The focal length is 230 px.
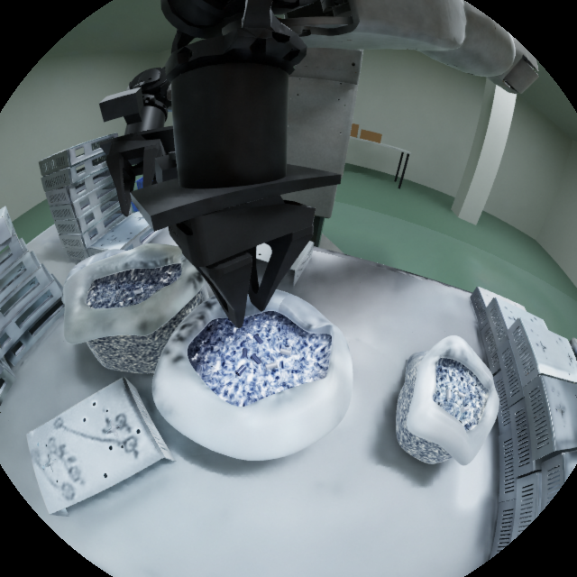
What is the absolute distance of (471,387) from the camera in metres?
0.154

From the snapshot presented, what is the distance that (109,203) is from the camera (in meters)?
0.357

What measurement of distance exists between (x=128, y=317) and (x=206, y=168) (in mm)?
119

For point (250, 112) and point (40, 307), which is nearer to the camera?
point (250, 112)

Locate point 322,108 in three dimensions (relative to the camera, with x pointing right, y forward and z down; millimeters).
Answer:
(83, 451, -443)

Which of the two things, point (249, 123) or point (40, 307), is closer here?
point (249, 123)

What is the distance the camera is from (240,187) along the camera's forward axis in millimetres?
87

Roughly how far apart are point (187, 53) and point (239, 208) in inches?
2.96

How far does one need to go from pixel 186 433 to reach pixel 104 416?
0.287ft

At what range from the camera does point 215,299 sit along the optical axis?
188 millimetres

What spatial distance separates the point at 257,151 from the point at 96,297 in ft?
0.662

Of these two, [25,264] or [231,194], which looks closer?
[231,194]

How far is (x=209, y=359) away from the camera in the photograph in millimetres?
157

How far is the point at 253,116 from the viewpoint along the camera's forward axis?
7.4cm

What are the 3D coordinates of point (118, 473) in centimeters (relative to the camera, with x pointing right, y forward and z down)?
(-12.0, 9.5, 13.1)

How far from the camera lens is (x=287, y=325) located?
0.621 ft

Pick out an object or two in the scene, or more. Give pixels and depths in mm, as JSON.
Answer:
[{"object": "metal cover", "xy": [63, 153], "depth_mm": 179}]

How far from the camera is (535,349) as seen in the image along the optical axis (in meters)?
0.138
